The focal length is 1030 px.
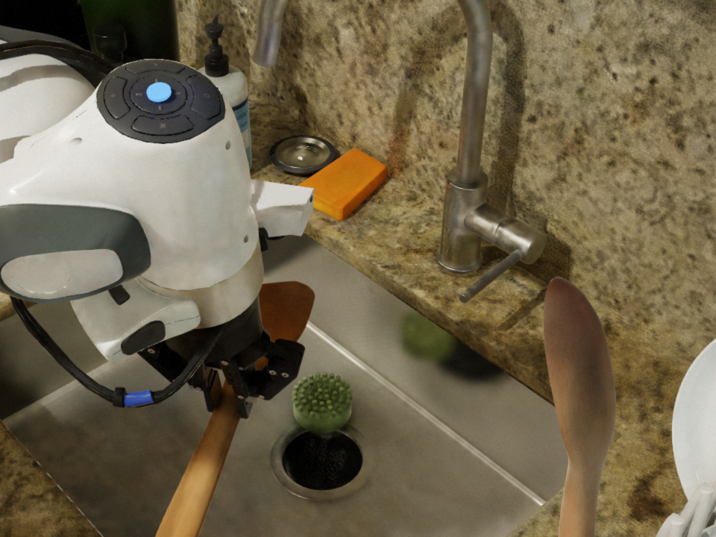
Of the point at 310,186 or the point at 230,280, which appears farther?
the point at 310,186

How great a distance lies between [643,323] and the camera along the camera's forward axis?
3.302 ft

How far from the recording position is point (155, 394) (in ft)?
2.212

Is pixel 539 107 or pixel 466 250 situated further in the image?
pixel 466 250

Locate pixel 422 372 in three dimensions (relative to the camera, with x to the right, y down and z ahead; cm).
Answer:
(6.8, 11.0, 109.8)

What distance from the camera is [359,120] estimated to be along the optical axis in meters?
1.201

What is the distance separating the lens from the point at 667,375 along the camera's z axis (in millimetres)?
965

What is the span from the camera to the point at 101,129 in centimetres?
56.5

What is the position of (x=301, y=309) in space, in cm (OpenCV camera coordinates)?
(-5.2, 3.8, 95.8)

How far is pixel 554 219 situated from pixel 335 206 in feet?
0.790

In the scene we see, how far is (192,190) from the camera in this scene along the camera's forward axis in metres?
0.587

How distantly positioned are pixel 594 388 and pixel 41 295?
0.326 metres

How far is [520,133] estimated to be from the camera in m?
1.017

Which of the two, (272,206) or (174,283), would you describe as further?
(272,206)

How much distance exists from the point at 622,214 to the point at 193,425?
0.501m

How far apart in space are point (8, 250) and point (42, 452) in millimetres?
558

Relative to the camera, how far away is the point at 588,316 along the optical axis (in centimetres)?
50.7
